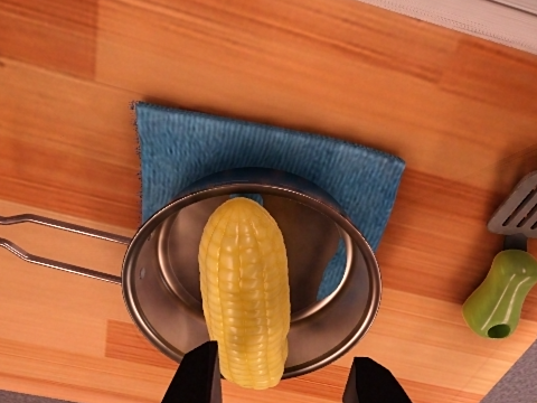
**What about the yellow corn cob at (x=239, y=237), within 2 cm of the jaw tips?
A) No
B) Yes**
A

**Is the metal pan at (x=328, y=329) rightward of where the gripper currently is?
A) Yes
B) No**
A

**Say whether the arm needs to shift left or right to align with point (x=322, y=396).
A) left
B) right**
B

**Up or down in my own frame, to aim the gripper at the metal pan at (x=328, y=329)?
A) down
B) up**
A

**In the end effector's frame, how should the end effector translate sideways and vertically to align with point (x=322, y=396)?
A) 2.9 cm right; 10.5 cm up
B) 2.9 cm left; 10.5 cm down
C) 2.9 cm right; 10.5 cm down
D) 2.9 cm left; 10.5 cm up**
C

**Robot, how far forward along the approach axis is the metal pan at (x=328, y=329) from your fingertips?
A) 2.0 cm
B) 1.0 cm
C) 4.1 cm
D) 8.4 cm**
C

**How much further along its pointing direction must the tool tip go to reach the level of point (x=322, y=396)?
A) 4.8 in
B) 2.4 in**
B

